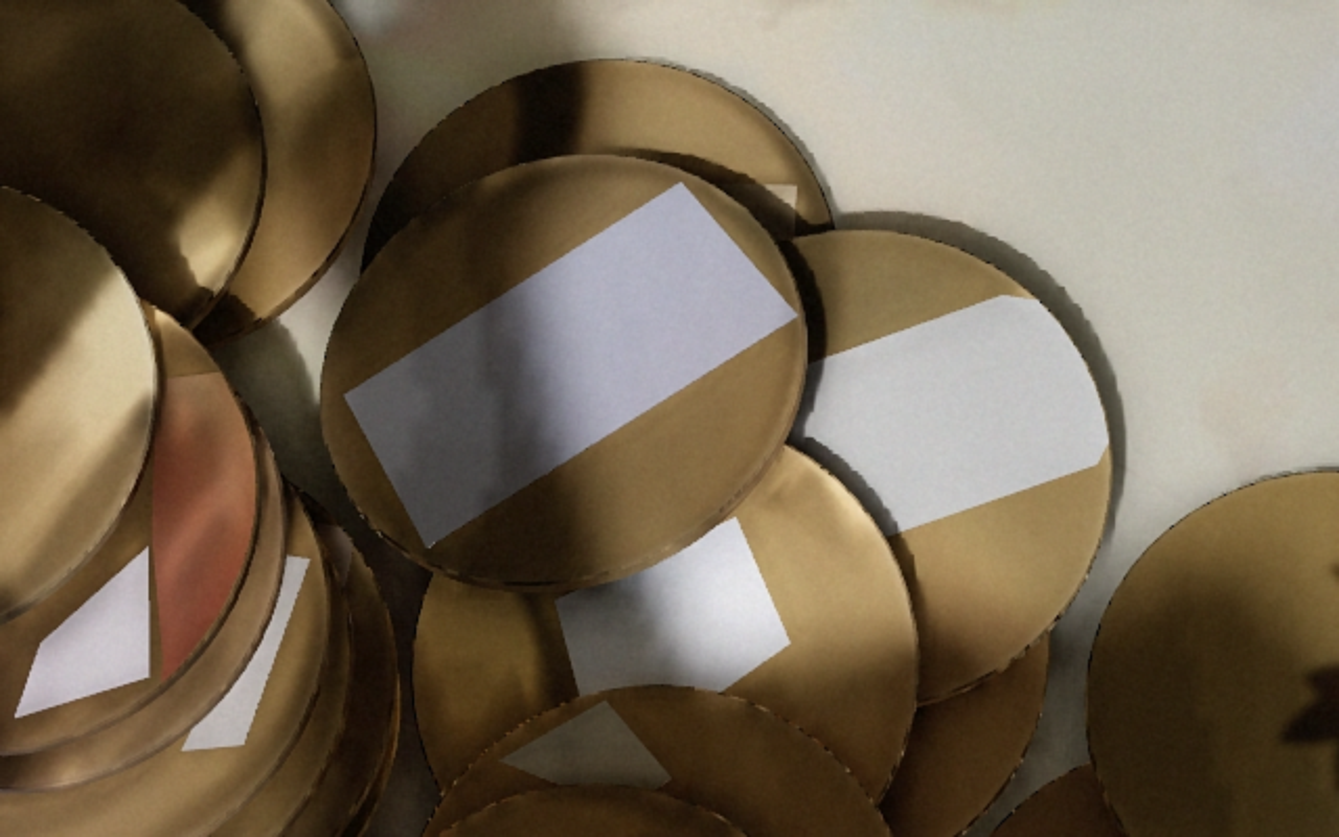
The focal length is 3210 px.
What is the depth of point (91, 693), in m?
0.346
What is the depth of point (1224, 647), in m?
0.348
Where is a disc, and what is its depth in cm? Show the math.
Position in the image: (143, 645)
Endpoints: (64, 744), (222, 368)
Size in the image = sqrt((222 - 64)^2 + (744 - 368)^2) = 408 px
Physical size ≈ 4.5 cm
Depth = focal length * physical size / size in the image = 3210 * 4.5 / 408 = 35.4 cm
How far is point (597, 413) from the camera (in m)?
0.354
